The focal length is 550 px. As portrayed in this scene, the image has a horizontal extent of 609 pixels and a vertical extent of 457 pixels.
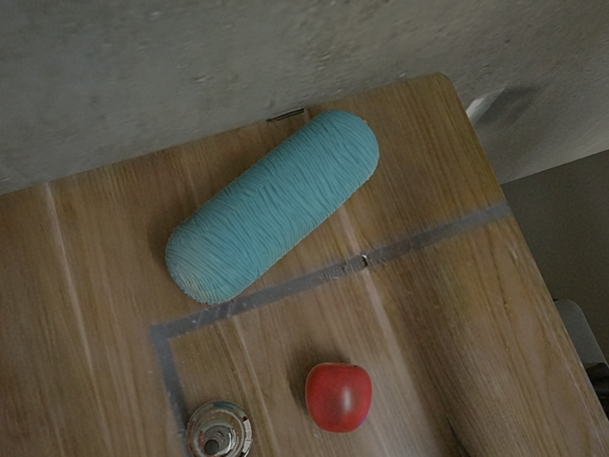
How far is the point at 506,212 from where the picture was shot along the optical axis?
734mm

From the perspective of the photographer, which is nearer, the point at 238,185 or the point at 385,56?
the point at 238,185

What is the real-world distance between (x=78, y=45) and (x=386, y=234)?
16.42 inches

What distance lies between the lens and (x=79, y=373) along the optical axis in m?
0.633

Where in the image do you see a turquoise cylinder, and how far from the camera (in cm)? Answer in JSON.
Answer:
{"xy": [269, 188], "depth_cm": 60.7}

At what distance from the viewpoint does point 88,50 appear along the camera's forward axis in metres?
0.489

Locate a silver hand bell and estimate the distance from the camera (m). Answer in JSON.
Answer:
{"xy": [224, 423], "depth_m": 0.587}

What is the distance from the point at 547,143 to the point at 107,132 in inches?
45.54

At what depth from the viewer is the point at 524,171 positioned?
1.645 meters

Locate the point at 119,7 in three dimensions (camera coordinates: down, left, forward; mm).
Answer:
(-182, 152, 454)

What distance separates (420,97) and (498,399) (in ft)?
1.344

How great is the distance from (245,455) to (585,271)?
1383 mm

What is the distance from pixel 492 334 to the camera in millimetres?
689

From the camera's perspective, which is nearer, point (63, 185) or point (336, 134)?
point (336, 134)

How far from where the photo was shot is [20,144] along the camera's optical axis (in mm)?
591

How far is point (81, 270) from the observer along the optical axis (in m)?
0.664

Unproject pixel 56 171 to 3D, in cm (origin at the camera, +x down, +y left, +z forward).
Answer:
(-7.0, 30.3, 67.3)

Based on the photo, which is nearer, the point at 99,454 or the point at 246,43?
the point at 246,43

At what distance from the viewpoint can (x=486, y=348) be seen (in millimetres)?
683
